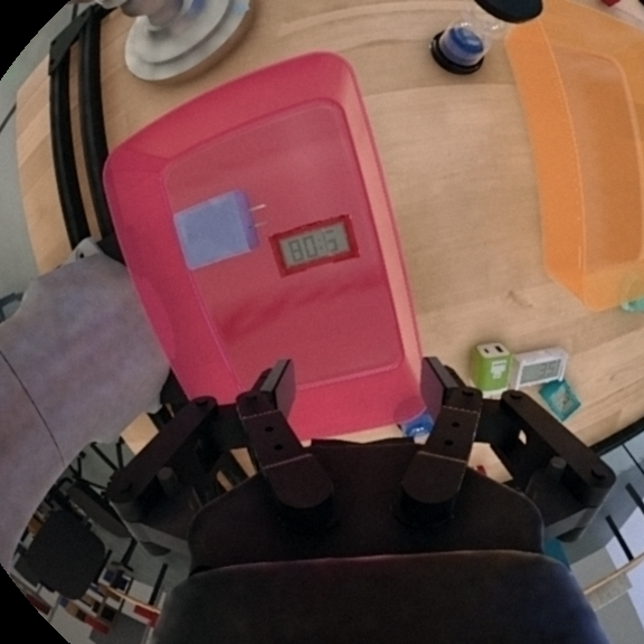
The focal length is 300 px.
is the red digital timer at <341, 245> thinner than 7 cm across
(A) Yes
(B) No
(A)
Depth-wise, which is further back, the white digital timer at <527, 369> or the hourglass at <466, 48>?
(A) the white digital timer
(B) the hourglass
(A)
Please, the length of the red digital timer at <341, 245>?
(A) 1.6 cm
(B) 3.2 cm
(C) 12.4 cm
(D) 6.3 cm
(D)
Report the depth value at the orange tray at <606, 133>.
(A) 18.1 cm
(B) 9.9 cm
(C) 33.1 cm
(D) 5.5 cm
(A)
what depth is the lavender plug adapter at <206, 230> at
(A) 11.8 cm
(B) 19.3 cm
(B)
